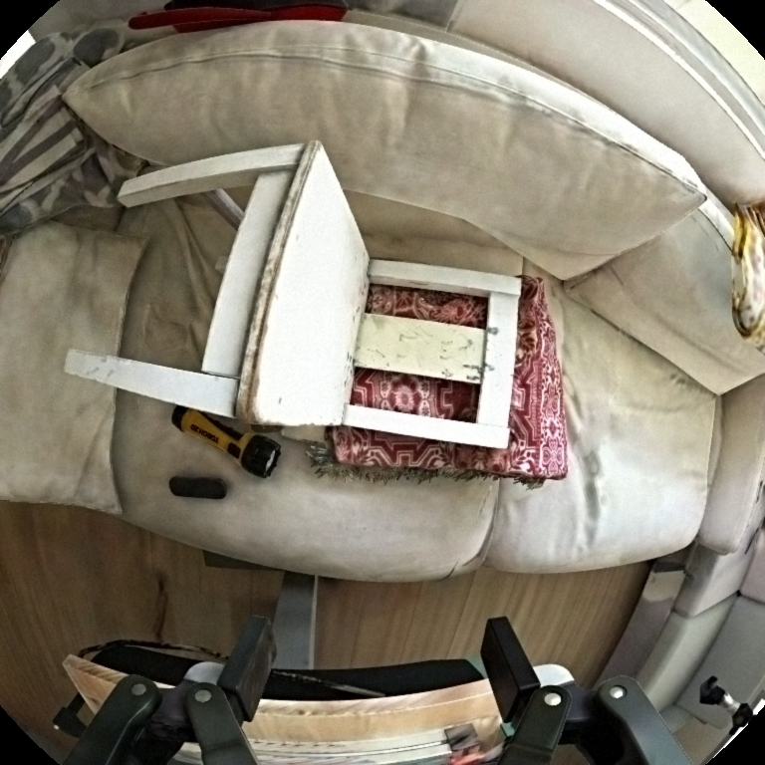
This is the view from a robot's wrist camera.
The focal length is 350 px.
sideways offset the white chair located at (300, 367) vs gripper
(Unit: mm) About 77 millimeters to the left, I think.
Per the end effector's camera, does it need to go up or down to point at the white chair? Up.
how much to nudge the hand left or right for pixel (442, 348)
(Unit: mm) Something like 90 millimeters to the right.
Do you know how far the fingertips are from pixel (348, 426)? (Unit: mm) Something like 416 millimeters.
Checking alignment with pixel (500, 175): does the arm go left or right? Right for pixel (500, 175).
Give the along-axis distance from the fingertip plane to pixel (442, 348). (Unit: mm) About 398 millimeters.
